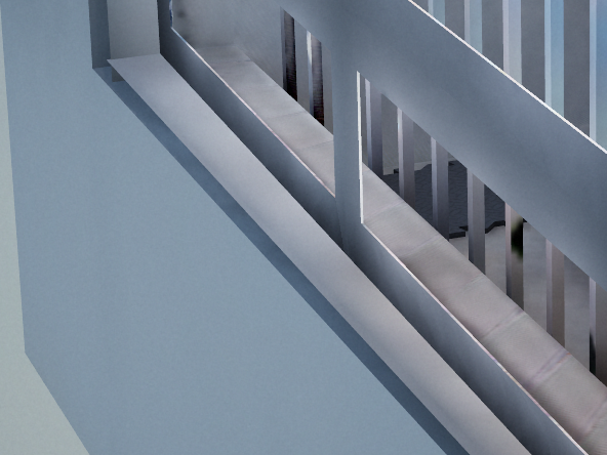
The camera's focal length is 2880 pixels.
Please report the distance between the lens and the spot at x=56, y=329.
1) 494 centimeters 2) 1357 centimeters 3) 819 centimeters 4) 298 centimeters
1)
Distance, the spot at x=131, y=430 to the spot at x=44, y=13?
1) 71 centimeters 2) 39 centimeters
1)
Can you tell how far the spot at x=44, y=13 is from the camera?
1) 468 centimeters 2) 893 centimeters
1)
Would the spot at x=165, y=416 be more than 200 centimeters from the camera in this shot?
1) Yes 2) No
1)
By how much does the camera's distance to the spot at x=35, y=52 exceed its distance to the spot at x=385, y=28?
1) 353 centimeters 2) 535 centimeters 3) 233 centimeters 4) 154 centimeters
4)
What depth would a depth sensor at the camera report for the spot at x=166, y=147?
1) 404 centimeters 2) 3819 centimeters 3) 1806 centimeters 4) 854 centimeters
1)
